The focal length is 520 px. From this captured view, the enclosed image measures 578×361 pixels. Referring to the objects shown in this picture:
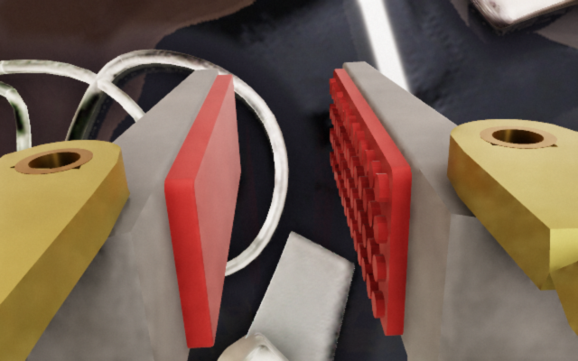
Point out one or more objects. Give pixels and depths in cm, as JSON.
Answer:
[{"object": "small grey offcut", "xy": [292, 324], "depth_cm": 11.4}]

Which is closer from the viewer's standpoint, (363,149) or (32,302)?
(32,302)

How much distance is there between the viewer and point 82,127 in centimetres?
11.7

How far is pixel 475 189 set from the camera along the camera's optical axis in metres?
0.039

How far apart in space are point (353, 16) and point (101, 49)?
0.061m

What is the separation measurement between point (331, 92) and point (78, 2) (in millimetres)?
70

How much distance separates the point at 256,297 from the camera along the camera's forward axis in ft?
0.383

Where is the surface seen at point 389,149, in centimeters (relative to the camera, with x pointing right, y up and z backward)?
(1.1, 0.4, -5.8)

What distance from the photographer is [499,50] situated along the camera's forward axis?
0.410 feet

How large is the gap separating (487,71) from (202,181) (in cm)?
9.1

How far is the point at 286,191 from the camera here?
117 millimetres

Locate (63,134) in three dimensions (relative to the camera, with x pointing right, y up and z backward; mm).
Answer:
(-53, 11, -121)

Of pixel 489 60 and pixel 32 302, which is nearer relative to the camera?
pixel 32 302

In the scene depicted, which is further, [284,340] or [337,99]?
[284,340]

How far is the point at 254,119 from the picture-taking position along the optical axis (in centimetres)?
12.2

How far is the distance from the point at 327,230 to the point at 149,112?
0.057m

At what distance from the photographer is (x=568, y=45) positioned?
0.125 meters

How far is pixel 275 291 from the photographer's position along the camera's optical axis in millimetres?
115
